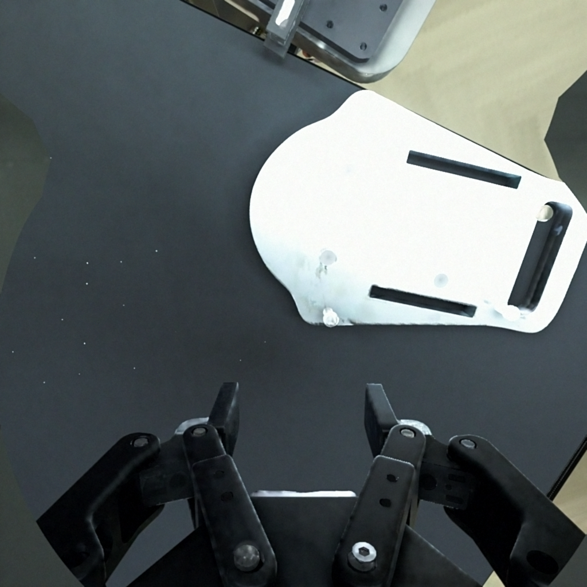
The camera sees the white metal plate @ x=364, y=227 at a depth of three hundred twenty-eight millimetres.
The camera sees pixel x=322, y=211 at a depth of three hundred twenty-four millimetres.
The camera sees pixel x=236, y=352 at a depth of three hundred seventy-five millimetres.
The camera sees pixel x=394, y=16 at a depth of three hundred eighteen millimetres.
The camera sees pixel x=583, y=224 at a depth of three hundred thirty-five millimetres.
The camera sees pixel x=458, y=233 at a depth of three hundred thirty-three millimetres.
